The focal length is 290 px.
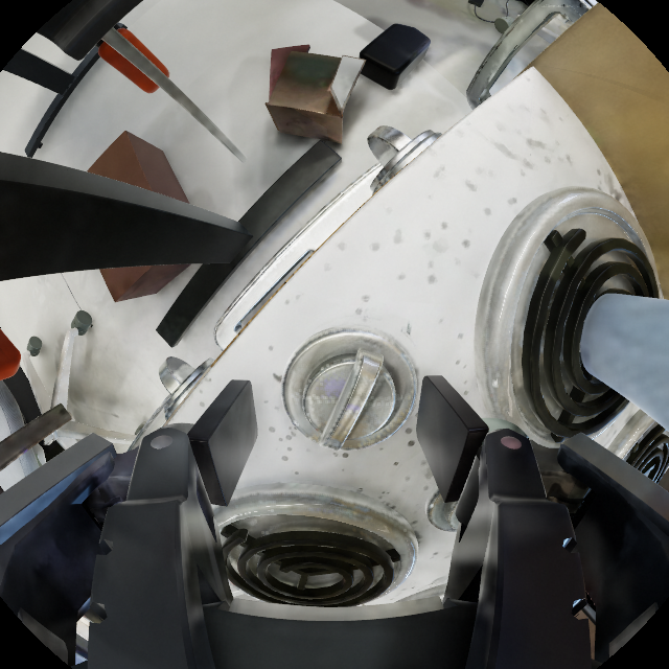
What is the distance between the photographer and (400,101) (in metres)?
0.546

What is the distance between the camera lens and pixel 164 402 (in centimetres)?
26.7

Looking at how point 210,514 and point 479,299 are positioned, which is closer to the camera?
point 210,514

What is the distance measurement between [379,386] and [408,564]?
4.75 inches

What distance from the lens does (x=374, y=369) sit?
0.094 m

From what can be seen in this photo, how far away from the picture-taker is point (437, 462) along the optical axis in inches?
2.84

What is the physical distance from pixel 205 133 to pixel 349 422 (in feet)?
2.598

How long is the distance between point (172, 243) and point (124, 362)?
61.3cm

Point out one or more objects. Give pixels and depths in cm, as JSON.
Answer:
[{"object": "carton", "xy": [315, 83], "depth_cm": 42.5}, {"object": "stove knob", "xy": [362, 387], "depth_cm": 9.4}, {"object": "oven knob", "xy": [393, 140], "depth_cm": 12.0}, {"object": "black box", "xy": [390, 56], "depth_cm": 44.0}]

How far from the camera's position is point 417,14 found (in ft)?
1.496

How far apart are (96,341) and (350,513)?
957mm

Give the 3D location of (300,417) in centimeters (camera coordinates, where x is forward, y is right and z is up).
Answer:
(11.3, -1.3, -3.3)

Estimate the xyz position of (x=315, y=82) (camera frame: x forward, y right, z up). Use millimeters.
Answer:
(425, -38, 496)

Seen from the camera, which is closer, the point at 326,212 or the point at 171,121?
the point at 326,212

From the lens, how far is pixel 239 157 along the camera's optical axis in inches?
5.40

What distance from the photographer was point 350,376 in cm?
9.9

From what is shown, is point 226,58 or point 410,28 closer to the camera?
point 410,28

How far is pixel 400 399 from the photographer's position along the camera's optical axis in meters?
0.110
